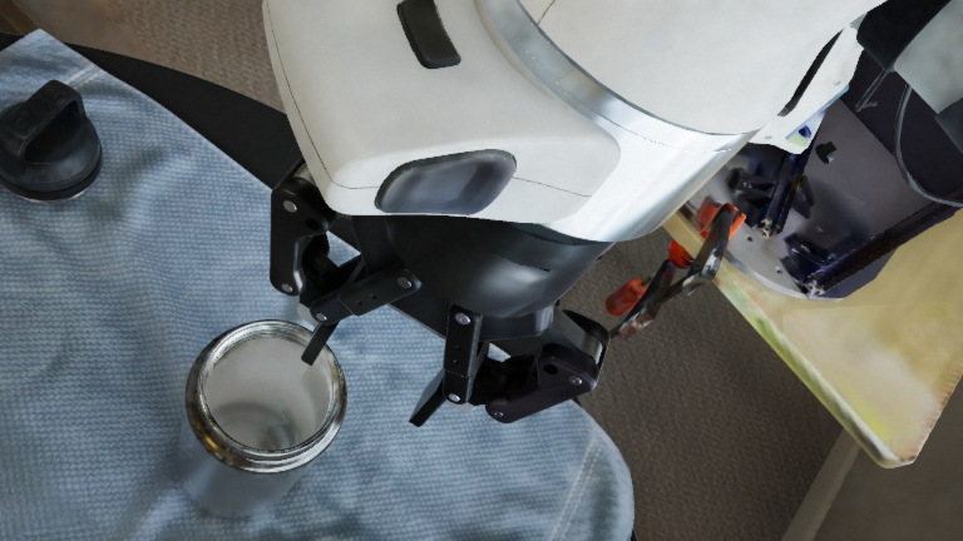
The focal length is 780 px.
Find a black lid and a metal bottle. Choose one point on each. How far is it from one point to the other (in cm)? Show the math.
Black lid: pixel (42, 130), depth ≈ 58.3 cm
Metal bottle: pixel (252, 442), depth ≈ 57.4 cm
Offset across the image ≈ 28.0 cm
Depth offset = 58.3 - 57.4 = 0.9 cm
Distance = sqrt(offset across the image^2 + depth offset^2) = sqrt(28.0^2 + 0.9^2) = 28.0 cm
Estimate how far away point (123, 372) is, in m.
0.58
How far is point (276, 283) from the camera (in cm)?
31.7
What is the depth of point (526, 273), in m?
0.24
